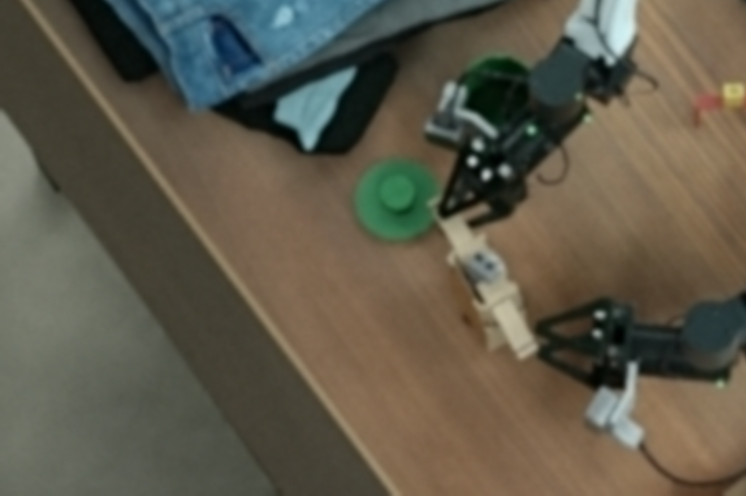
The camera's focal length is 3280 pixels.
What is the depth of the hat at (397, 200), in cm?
380.6
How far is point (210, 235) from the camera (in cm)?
362.9
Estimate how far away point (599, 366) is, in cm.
345.8
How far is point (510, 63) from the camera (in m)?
3.661
